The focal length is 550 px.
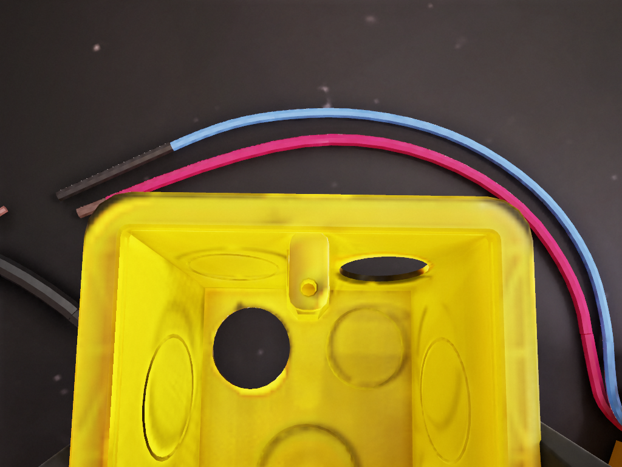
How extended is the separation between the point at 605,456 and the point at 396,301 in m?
0.104

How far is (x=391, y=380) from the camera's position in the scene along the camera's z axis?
131 mm

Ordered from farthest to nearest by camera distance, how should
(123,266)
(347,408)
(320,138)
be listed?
(320,138), (347,408), (123,266)

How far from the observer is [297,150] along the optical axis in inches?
7.47

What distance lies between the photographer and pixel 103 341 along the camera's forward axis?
9.0 cm

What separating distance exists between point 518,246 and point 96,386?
0.073 m

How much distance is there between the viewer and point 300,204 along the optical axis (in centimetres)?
9.4

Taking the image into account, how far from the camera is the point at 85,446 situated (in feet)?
0.290

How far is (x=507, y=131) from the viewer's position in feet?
0.629

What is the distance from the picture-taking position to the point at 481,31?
0.196 meters

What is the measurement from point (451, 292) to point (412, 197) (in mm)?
27

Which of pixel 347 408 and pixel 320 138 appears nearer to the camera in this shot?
pixel 347 408

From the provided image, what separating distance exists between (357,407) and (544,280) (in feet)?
0.299

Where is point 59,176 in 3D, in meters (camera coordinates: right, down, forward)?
(-0.085, -0.019, 0.188)

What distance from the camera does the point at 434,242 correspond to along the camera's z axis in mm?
99

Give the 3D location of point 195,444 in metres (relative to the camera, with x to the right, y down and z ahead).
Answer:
(-0.026, 0.048, 0.126)

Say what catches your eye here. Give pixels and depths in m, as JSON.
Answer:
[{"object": "black power cable", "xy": [22, 274], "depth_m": 0.172}]

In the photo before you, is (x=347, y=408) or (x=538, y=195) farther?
(x=538, y=195)
